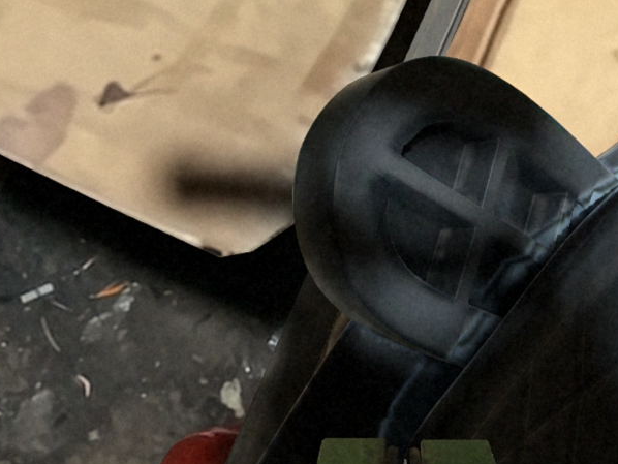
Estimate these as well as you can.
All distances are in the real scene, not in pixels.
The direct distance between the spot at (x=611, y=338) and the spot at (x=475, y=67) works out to 62 mm.
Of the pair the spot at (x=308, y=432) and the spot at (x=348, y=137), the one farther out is the spot at (x=308, y=432).
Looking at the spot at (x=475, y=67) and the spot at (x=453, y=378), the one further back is the spot at (x=453, y=378).
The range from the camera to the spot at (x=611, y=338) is 148 mm.
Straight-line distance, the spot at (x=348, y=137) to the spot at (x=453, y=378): 69 mm.
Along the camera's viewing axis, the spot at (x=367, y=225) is 131 mm out.
